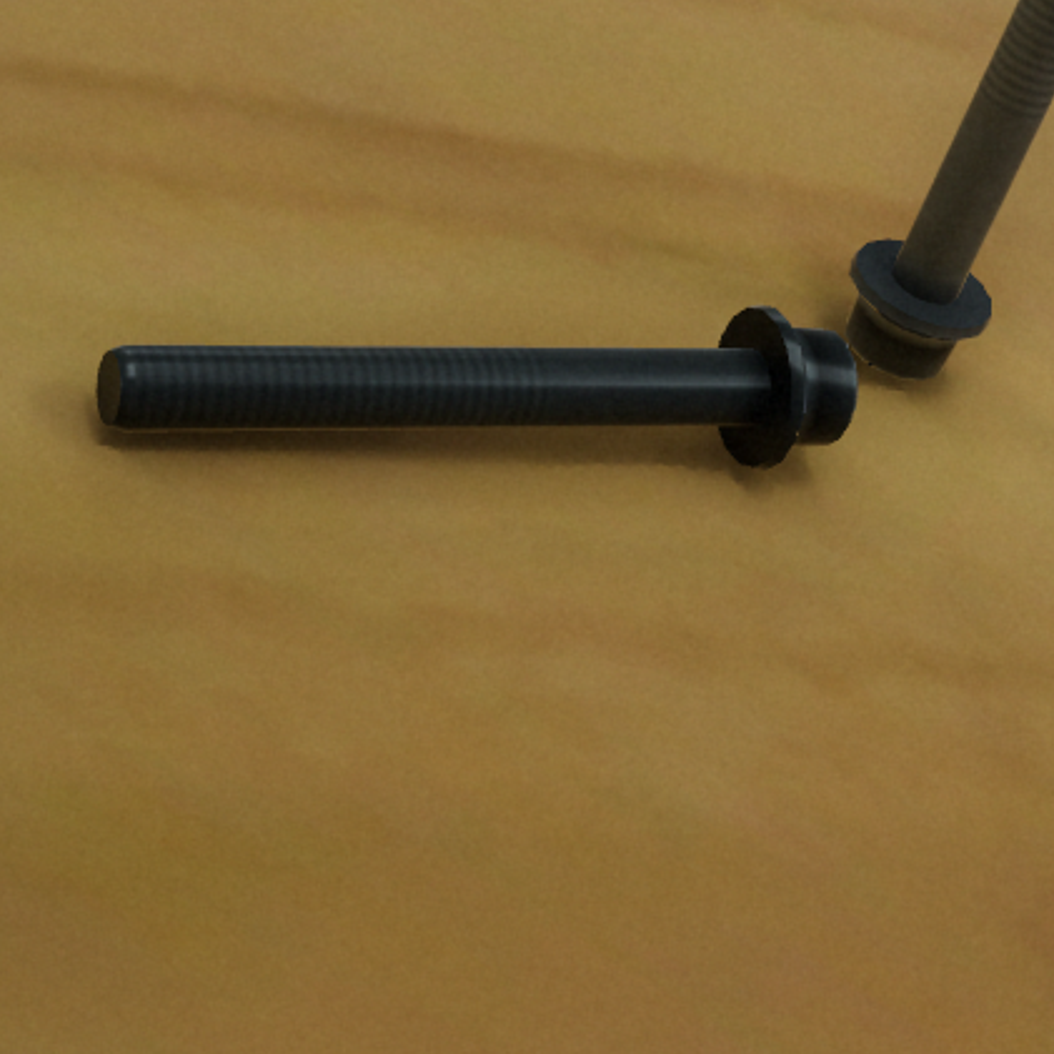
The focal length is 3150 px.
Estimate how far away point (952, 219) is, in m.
0.25
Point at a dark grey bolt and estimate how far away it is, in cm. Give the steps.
Position in the image: (762, 391)
Opposite edges: (110, 349), (858, 393)
Size in the image = √((858 - 110)² + (393 - 349)²) = 749 px
True size ≈ 5.6 cm
Distance from the camera = focal length × true size / size in the image = 3150 × 5.6 / 749 = 23.6 cm
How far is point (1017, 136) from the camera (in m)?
0.24
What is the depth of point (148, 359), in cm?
20.8
